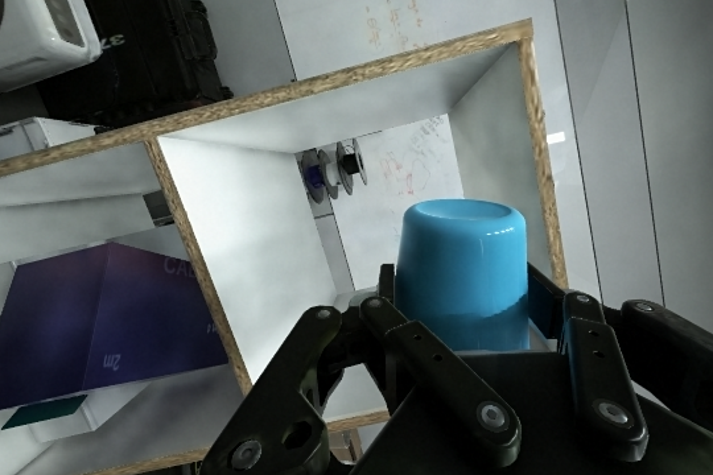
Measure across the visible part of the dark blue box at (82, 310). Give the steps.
Real size: about 14.4 cm
Edges: (68, 252), (103, 390)
Apparent size = sqrt((103 - 68)^2 + (390 - 252)^2) = 142 px
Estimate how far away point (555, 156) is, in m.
1.322
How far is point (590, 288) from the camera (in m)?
1.406
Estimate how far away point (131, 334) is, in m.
0.281
